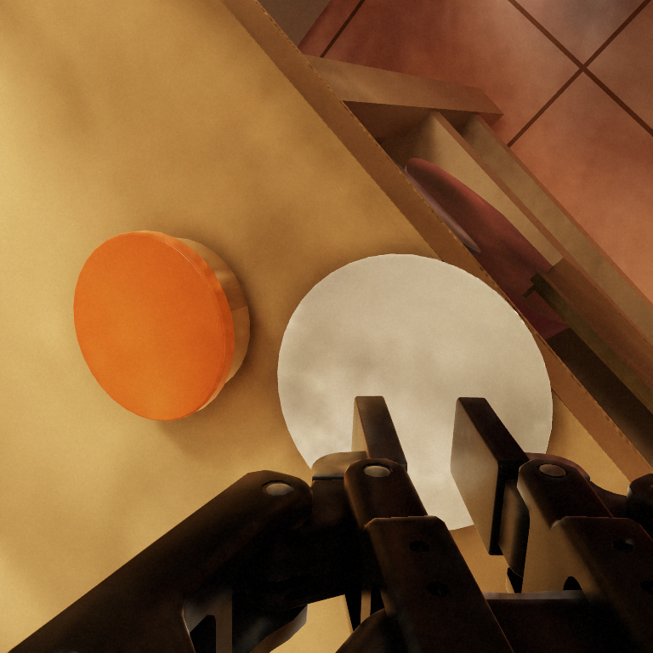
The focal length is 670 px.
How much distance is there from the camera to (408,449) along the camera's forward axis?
25.5 centimetres

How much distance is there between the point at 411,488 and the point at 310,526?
0.060 ft

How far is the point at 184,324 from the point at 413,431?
9.7cm

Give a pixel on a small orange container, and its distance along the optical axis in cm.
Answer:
(167,332), 26.6 cm

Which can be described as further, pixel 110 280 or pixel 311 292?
pixel 110 280

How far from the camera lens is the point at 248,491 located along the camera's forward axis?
0.114 m

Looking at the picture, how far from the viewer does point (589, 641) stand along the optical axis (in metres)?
0.086

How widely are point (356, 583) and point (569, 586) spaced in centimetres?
3.8

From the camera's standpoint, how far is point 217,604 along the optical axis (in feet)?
0.317

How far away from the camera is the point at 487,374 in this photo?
234 millimetres

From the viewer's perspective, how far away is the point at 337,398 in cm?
26.2

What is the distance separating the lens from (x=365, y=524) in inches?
4.12

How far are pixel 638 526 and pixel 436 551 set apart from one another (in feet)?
0.104

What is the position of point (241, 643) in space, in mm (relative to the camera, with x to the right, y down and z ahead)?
(-14, 52, 110)

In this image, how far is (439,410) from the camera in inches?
9.71

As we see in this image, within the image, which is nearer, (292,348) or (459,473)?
(459,473)

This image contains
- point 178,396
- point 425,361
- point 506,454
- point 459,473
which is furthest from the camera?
point 178,396

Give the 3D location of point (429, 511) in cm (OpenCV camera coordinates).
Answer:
(3.8, 6.7, 24.5)
